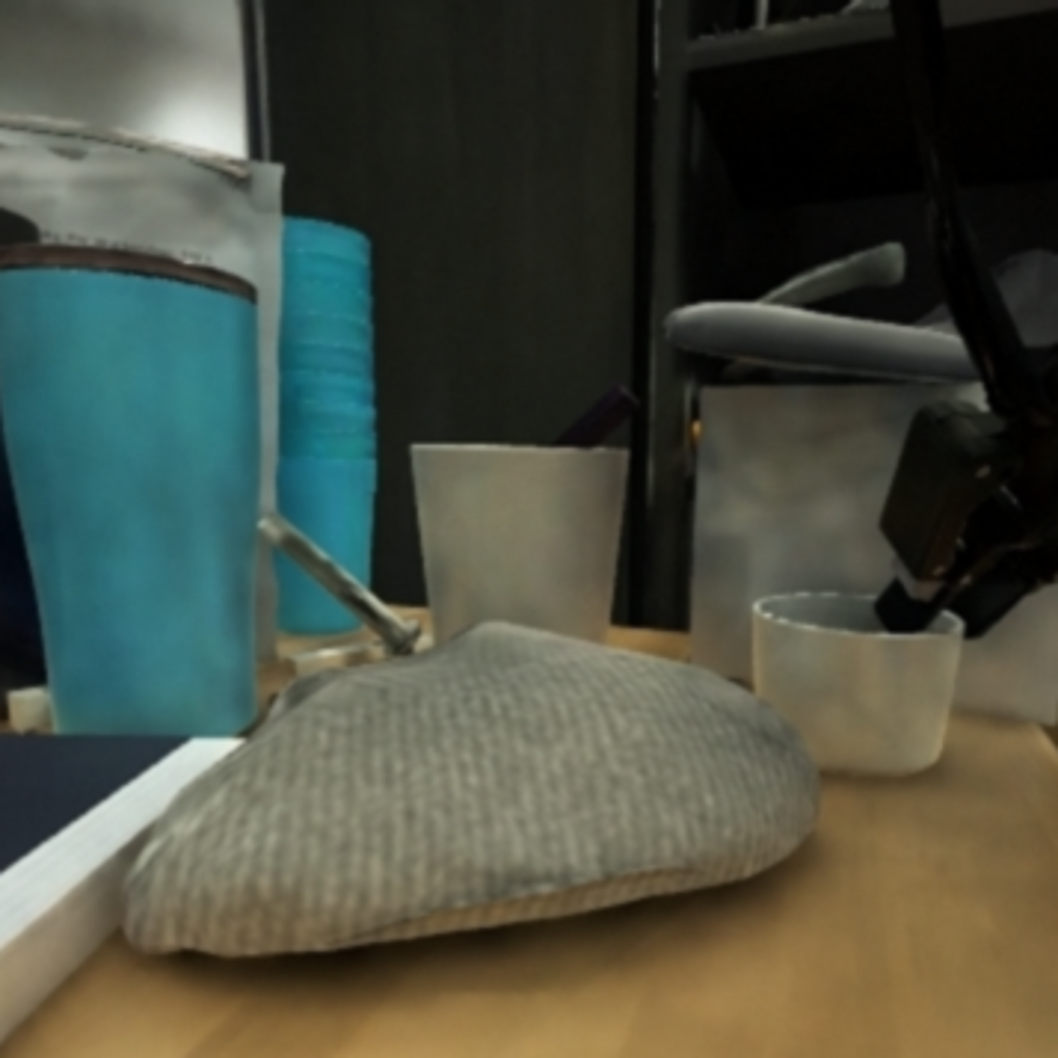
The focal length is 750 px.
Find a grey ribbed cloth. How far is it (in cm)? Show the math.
Pixel: (609, 777)
Edges: (157, 823), (796, 729)
Size in pixels = √((796 - 157)² + (823 - 729)²) = 646 px
True size ≈ 16.9 cm
Depth = focal length × true size / size in pixels = 750 × 16.9 / 646 = 19.6 cm
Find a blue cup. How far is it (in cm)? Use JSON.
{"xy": [309, 446], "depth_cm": 45.5}
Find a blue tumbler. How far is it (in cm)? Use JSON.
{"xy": [146, 617], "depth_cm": 27.1}
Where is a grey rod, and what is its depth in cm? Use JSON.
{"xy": [377, 617], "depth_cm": 33.8}
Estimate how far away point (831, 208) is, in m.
1.108
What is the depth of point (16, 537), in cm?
30.9
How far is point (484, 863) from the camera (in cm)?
16.7
